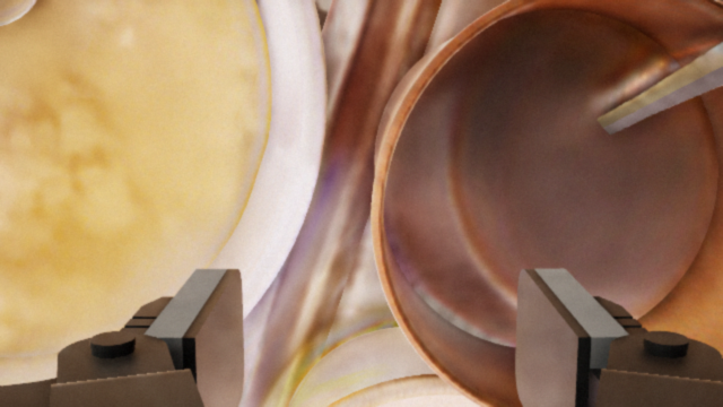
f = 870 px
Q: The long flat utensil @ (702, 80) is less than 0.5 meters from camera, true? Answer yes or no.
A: Yes.
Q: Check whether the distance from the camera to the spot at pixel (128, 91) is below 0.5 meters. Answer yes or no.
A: Yes.
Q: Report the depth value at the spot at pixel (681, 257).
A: About 0.296 meters.
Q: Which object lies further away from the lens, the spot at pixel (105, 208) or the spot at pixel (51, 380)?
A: The spot at pixel (105, 208).
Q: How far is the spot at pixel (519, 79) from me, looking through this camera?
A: About 0.281 meters.
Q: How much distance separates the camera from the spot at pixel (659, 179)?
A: About 0.290 meters.
